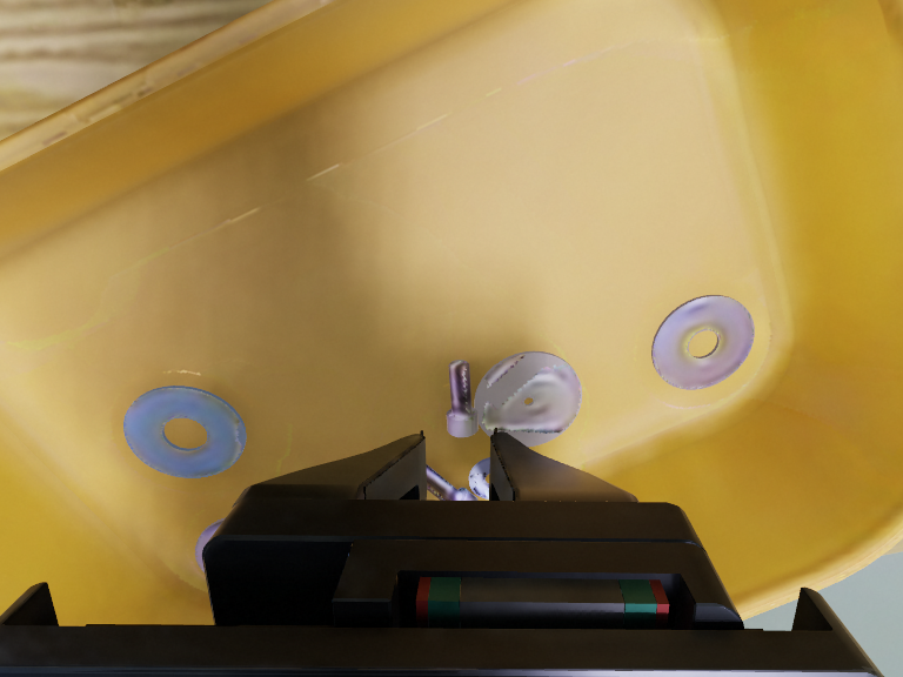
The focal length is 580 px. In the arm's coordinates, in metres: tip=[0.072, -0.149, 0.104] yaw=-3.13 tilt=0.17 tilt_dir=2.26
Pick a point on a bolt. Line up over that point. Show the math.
Bolt: pixel (466, 416)
Spot straight below the gripper: (456, 432)
Offset right in the image ≈ 0.003 m
Offset up in the image ≈ 0.004 m
Image right, in the arm's axes = (cos(yaw), sin(yaw)) = (cos(-3.13), sin(-3.13)) = (-1.000, -0.012)
Image up, in the arm's axes = (-sin(yaw), cos(yaw)) = (0.012, -1.000)
Move = offset right · image right + offset up · image up = 0.003 · (-1.000, -0.012) + 0.004 · (0.012, -1.000) = (-0.003, -0.004) m
Goal = tip + move = (0.072, -0.149) + (-0.003, -0.004) = (0.069, -0.153) m
Distance to move = √((-0.003)² + (-0.004)²) = 0.005 m
Already lined up (within 0.02 m)? 0.005 < 0.02, so yes
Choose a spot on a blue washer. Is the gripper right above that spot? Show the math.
Blue washer: pixel (227, 435)
Spot straight below the gripper: (456, 432)
Offset right in the image ≈ -0.068 m
Offset up in the image ≈ -0.001 m
Image right, in the arm's axes = (cos(yaw), sin(yaw)) = (cos(-3.13), sin(-3.13)) = (-1.000, -0.012)
Image up, in the arm's axes = (-sin(yaw), cos(yaw)) = (0.012, -1.000)
Move = offset right · image right + offset up · image up = -0.068 · (-1.000, -0.012) + (-0.001) · (0.012, -1.000) = (0.068, 0.002) m
Goal = tip + move = (0.072, -0.149) + (0.068, 0.002) = (0.140, -0.147) m
Distance to move = √(0.068² + 0.002²) = 0.068 m
Lined up (within 0.02 m)? 0.068 ≥ 0.02, so no
